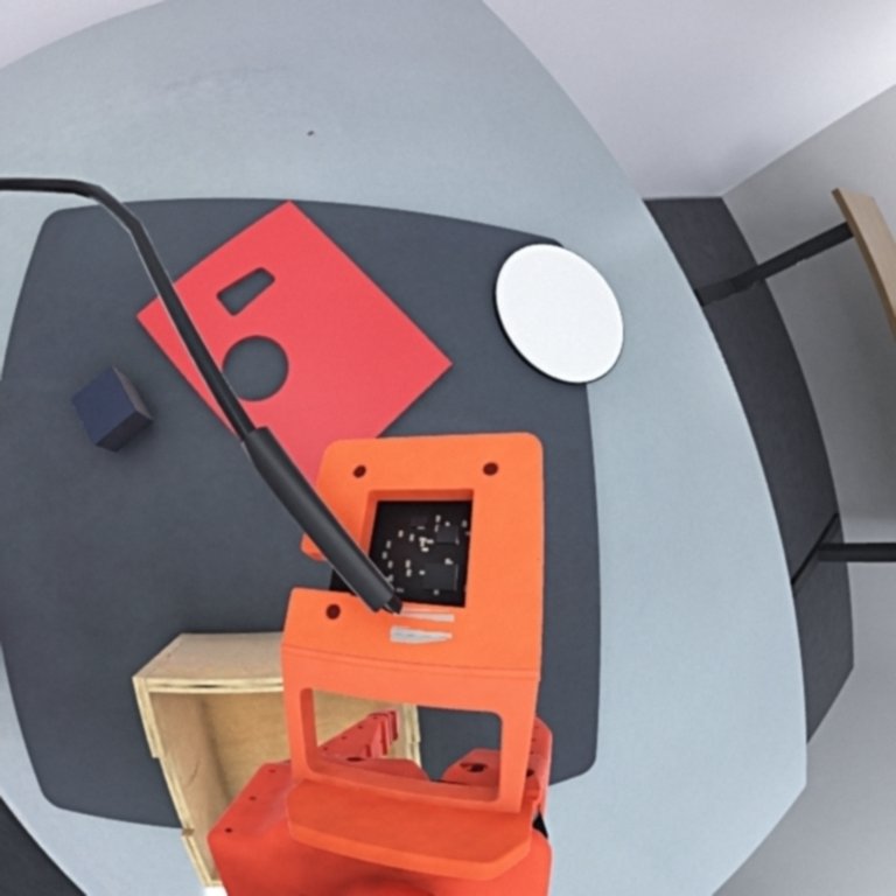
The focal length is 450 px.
Find the left/right offset of the dark cube relative to the tips of the gripper. I need it in centimeters. Use signs: + is right.
Answer: -15.7
How far do the fingertips need to slide left or right to match up with the point at (718, 539) (centimeters)? Use signs: + is right.
Answer: 23.7
Going 42 centimetres along the direction the fingers point: short of the point at (706, 735) still? (yes/no)
Answer: No.
distance left right from fingers to the point at (706, 735) (centimeters)? Use signs: + is right.
Answer: 24.6
need the TCP aimed at the dark cube, camera frame up or down?
Answer: up
Left or right of the claw is the point at (579, 494)?
Answer: right
2 centimetres forward along the gripper axis — would that still leave it short of the dark cube? (yes/no)
Answer: No.
